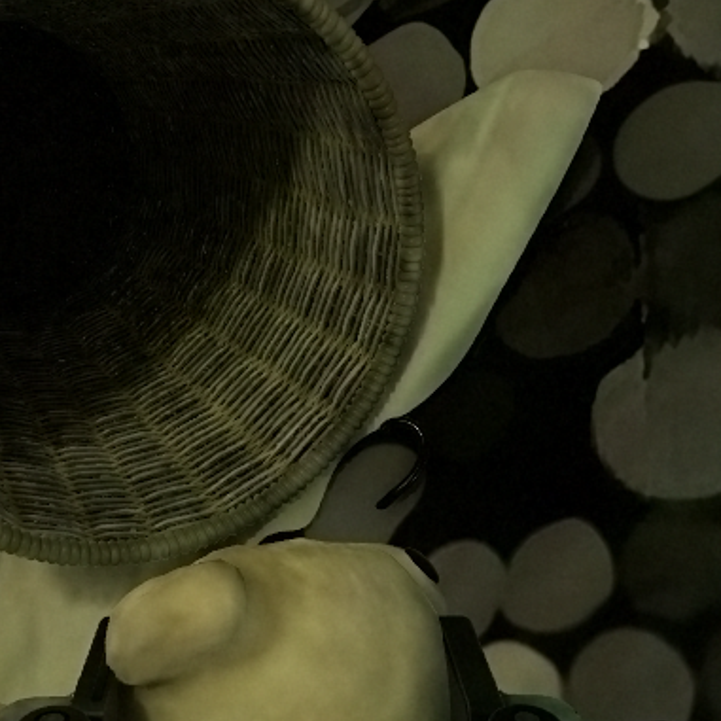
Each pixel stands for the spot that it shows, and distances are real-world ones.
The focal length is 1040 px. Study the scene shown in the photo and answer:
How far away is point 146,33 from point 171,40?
15 millimetres

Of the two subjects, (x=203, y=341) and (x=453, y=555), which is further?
(x=203, y=341)

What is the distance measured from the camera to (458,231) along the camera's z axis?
1.804 feet

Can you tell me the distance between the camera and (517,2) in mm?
613

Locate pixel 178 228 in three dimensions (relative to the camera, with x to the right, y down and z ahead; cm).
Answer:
(-11.7, -8.5, 66.6)

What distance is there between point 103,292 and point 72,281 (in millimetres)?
30

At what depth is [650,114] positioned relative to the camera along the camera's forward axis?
1.841ft

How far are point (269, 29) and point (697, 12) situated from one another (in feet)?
0.77

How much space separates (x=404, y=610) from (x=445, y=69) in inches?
18.58

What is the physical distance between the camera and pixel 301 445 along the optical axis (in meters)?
0.54

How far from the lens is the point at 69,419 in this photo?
57.6cm

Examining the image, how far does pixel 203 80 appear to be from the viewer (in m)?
0.59

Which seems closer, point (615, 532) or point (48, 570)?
point (615, 532)

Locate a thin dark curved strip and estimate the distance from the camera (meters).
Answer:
(424, 441), 0.535 meters

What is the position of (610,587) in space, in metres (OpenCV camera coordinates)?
(0.109, 0.099, 0.465)

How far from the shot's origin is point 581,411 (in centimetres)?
51.1

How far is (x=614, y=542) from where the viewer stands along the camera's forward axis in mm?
475

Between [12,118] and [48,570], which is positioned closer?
[48,570]
